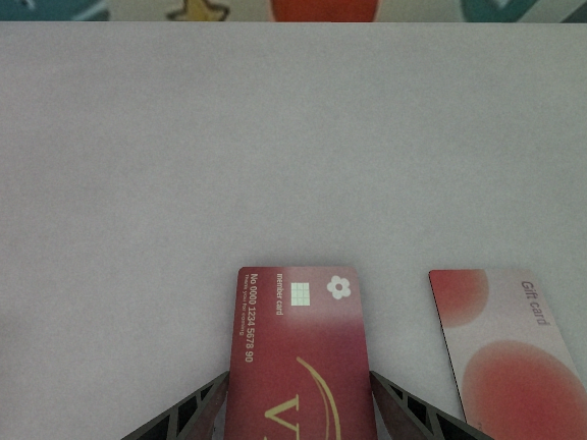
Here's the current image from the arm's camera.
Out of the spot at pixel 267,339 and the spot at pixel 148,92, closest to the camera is the spot at pixel 267,339.
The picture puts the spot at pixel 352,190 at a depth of 6 inches.
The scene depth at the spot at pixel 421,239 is 5 inches.
